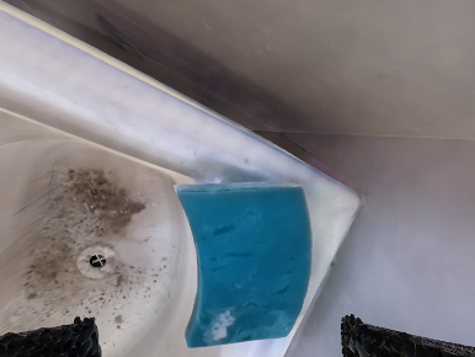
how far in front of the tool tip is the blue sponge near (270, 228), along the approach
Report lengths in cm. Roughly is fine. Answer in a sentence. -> Only counting the approach direction, the blue sponge is forward of the fingertip plane by 5 cm.
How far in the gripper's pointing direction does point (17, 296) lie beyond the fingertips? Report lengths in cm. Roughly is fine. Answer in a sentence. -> Looking down the gripper's axis, the fingertips are behind point (17, 296) by 25 cm.
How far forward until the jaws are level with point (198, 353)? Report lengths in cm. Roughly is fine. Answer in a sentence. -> In the pointing direction, the distance still to close between the jaws and point (198, 353) is 17 cm.
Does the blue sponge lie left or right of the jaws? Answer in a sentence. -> Compared with the jaws, the blue sponge is off to the right.
